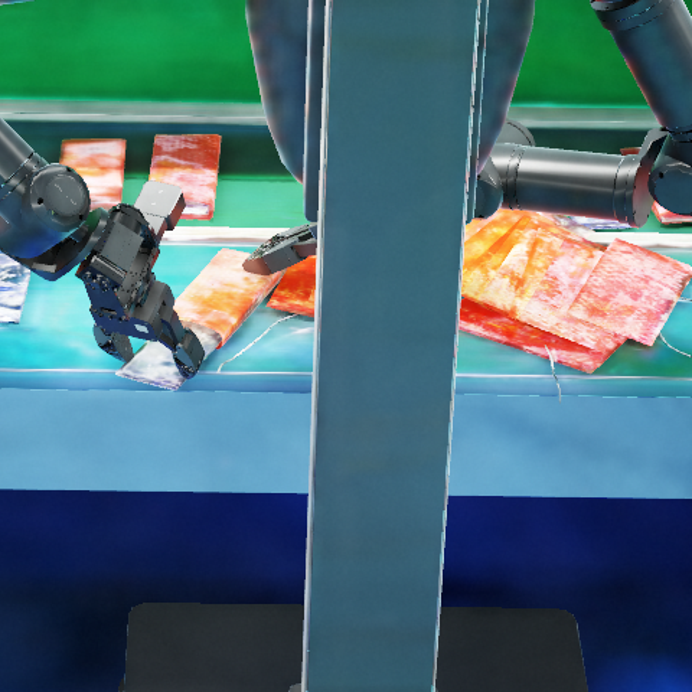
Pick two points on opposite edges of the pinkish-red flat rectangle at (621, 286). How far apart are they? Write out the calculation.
True size ≈ 11.0 cm
Endpoints: (589, 274), (673, 307)
Size in pixels = √((673 − 589)² + (307 − 274)²) = 90 px
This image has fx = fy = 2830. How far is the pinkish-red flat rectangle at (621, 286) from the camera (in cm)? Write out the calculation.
Distance from the camera = focal length × true size / size in pixels = 2830 × 11.0 / 90 = 345.9 cm
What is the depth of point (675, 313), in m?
3.456
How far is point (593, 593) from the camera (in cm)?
417.5
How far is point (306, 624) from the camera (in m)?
3.194
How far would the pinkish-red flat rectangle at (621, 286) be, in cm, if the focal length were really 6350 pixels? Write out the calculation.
Distance from the camera = focal length × true size / size in pixels = 6350 × 11.0 / 90 = 776.1 cm
